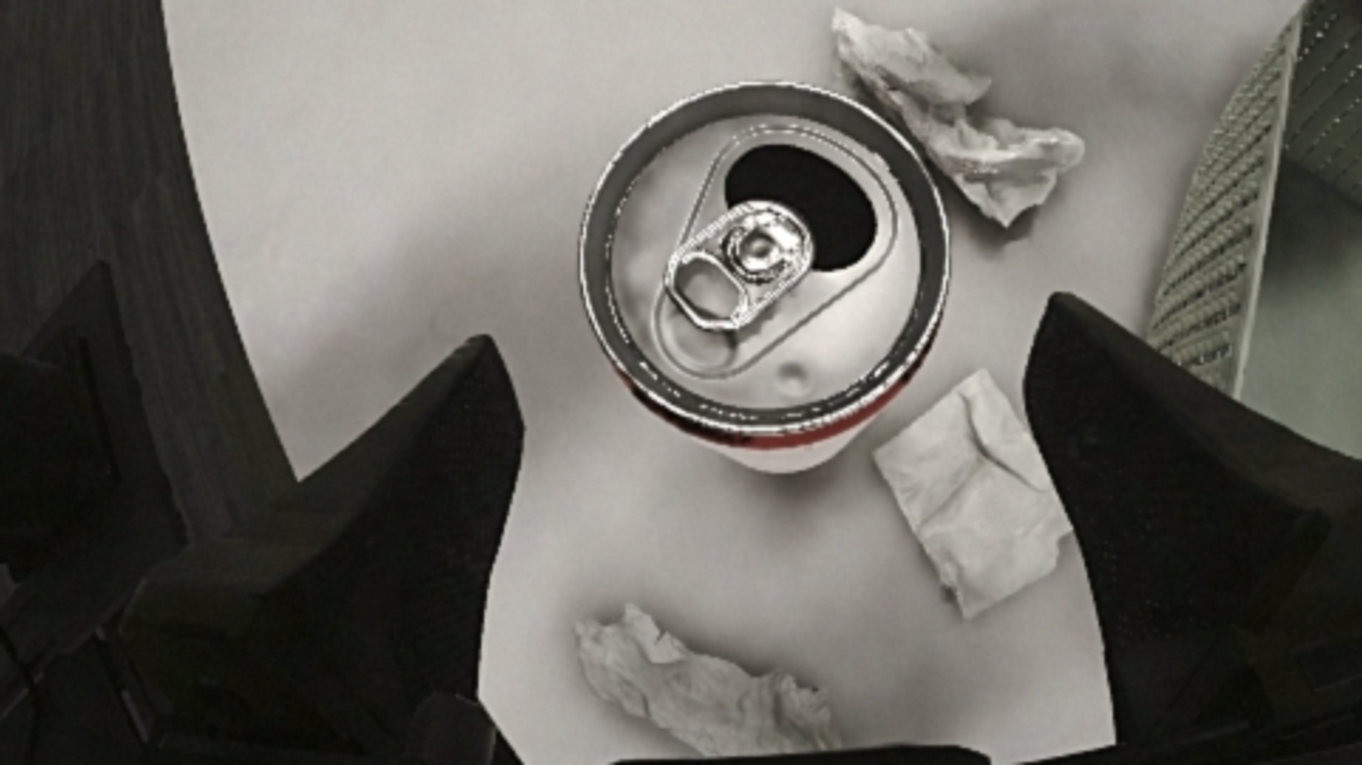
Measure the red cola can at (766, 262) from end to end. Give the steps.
Actual size ≈ 5.5 cm
Opposite edges: (634, 395), (897, 132)
Size in pixels = √((897 − 634)² + (395 − 132)²) = 372 px
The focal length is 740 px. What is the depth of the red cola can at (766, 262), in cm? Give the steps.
Distance = focal length × actual size ÷ size in pixels = 740 × 5.5 ÷ 372 = 10.9 cm
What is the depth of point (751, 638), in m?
0.23
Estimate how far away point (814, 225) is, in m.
0.16
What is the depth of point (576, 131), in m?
0.27
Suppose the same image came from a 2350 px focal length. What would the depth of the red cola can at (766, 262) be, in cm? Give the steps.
Distance = focal length × actual size ÷ size in pixels = 2350 × 5.5 ÷ 372 = 34.7 cm
